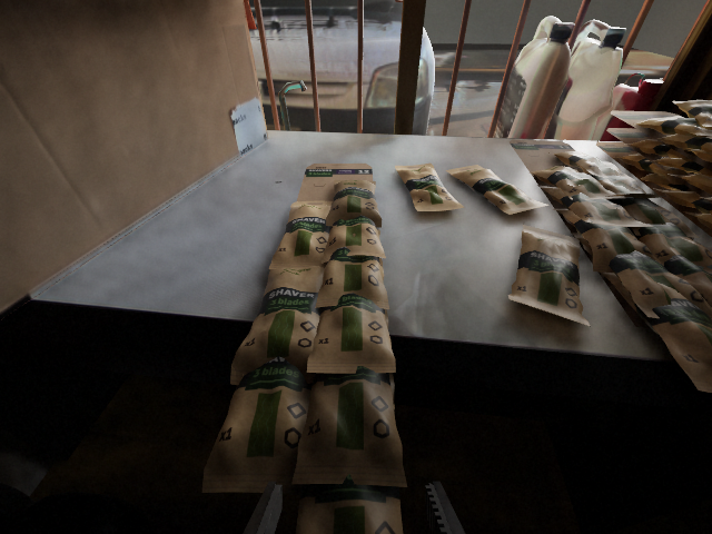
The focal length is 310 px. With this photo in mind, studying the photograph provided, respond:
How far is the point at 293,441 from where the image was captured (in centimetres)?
19.4

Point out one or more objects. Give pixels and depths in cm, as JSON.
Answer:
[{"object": "brown packaging", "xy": [674, 194], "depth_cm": 43.4}, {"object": "white jerrycan", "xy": [545, 56], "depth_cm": 60.0}, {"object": "brown pouch strip", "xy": [619, 233], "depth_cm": 33.7}]

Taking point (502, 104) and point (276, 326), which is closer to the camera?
point (276, 326)

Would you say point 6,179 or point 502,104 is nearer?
point 6,179

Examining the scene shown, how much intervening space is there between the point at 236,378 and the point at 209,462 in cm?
5.3

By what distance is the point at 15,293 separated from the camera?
29.7 cm

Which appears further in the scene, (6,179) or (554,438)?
(554,438)

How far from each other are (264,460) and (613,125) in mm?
906

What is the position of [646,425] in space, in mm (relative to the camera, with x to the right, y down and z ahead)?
(234, 127, 249)

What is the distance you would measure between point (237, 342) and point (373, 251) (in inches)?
6.11

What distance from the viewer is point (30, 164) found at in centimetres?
28.8

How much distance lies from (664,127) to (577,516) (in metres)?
0.81

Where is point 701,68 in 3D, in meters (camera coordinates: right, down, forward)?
(0.621, -0.357, 0.556)

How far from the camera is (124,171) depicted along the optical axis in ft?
1.22

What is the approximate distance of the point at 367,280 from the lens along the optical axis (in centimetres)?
28.1

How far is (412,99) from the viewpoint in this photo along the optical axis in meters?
0.63

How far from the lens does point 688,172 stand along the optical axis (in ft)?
1.46

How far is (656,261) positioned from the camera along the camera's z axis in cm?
31.4
